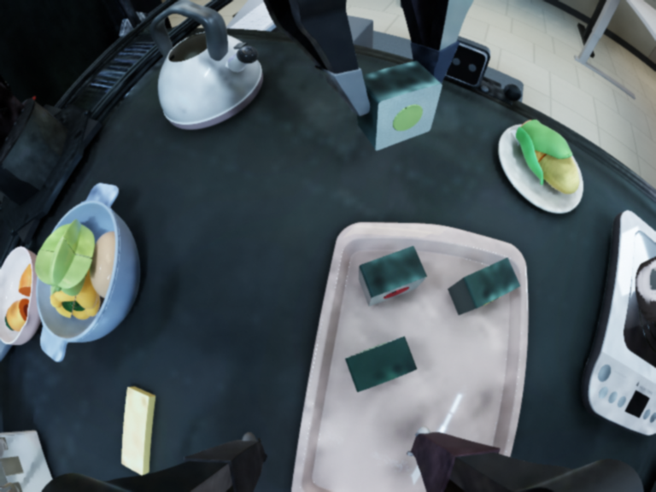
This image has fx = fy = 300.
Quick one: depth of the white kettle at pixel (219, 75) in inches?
The depth is 9.6 in.

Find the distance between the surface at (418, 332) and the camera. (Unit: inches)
Close to 7.8 in.

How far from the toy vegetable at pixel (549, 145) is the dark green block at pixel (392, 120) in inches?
It comes to 6.5 in.

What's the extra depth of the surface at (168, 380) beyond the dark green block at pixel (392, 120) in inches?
About 2.5 in further away.

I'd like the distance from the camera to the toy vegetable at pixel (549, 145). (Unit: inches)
Its depth is about 7.7 in.

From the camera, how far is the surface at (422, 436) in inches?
Roughly 3.4 in from the viewpoint.

